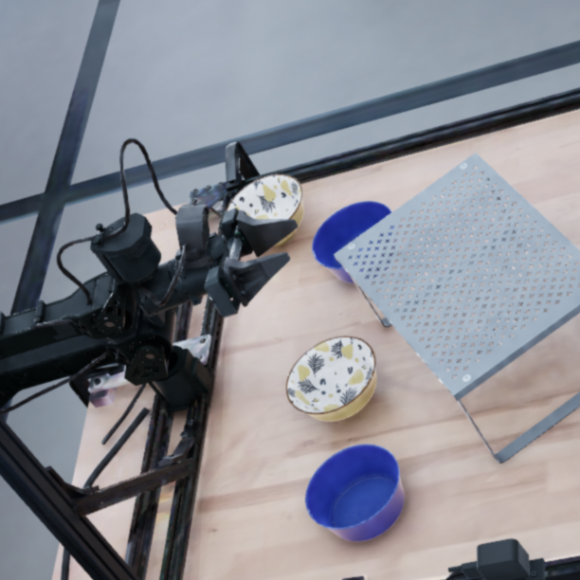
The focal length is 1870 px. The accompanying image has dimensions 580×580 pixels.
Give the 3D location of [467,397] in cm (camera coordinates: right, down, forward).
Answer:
(21.2, 12.8, 224.3)

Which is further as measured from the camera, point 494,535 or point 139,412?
point 139,412

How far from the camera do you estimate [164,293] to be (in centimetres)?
227.8

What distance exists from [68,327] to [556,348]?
604 millimetres

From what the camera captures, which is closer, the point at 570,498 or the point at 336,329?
the point at 570,498

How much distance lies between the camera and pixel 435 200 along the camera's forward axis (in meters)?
2.29

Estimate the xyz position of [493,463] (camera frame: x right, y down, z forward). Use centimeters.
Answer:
(23.3, 20.0, 215.8)

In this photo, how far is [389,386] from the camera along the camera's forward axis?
2312 mm

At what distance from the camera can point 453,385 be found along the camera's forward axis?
6.808 feet

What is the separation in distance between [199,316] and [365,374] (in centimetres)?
33.4

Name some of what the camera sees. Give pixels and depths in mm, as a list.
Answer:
- grey perforated shelf riser [562,311]: 2077 mm
- patterned bowl [352,372]: 2332 mm
- blue bowl [343,494]: 2224 mm

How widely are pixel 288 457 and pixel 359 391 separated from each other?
0.12 meters

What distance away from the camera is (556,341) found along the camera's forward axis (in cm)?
224.0

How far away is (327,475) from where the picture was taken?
7.257 feet

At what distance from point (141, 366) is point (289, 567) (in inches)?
13.28

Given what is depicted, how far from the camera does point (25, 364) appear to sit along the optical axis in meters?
2.41

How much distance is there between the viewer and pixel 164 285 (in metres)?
2.28

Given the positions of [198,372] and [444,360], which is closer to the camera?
[444,360]
